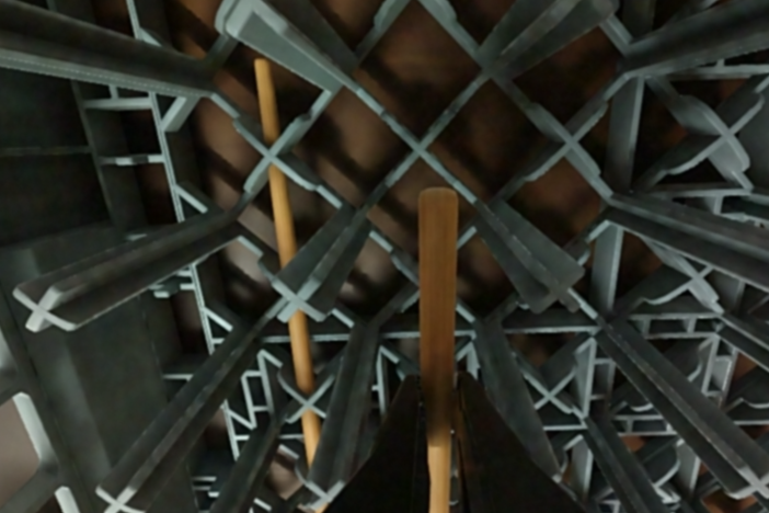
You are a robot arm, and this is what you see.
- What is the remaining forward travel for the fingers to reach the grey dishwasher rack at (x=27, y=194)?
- The grey dishwasher rack at (x=27, y=194) is 0.057m ahead.
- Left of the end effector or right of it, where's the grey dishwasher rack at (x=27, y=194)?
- I'd say left.
